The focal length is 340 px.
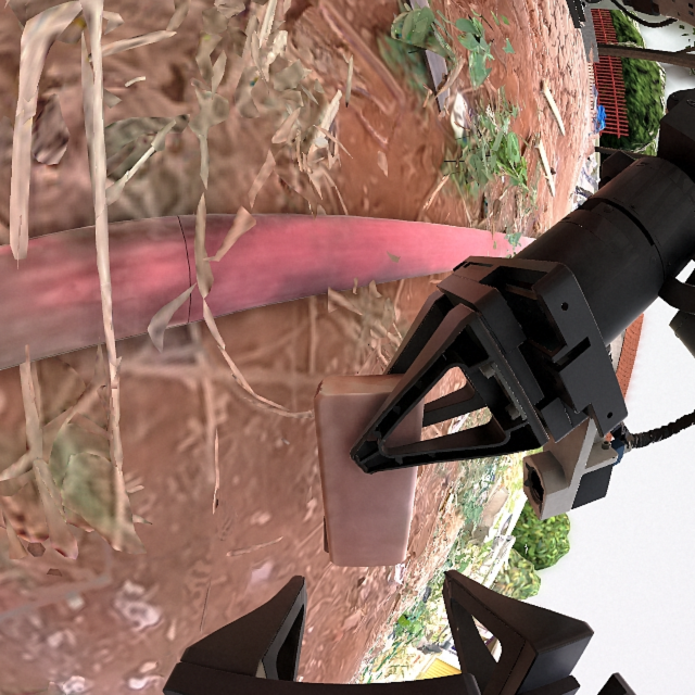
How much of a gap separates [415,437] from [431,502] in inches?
14.36

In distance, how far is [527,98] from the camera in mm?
429

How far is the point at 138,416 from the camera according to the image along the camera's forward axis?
12.1cm

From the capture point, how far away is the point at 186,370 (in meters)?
0.137

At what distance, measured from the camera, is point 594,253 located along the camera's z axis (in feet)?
0.331

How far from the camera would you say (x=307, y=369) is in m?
0.195

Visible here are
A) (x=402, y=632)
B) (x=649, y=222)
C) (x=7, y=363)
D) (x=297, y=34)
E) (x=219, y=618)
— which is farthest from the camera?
(x=402, y=632)

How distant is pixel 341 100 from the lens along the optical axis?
0.170 metres

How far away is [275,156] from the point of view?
139 mm

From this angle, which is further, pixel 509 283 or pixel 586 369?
pixel 509 283

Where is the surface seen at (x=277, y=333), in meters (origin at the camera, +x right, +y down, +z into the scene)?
(-0.035, -0.007, 0.169)

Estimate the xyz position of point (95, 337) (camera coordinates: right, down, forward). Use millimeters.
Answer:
(-84, -3, 91)

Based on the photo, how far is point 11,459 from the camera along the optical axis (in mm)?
78

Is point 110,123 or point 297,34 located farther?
point 297,34

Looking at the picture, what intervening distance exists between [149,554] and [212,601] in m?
0.058

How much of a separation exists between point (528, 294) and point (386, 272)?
4.73 inches

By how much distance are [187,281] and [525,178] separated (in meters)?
0.306

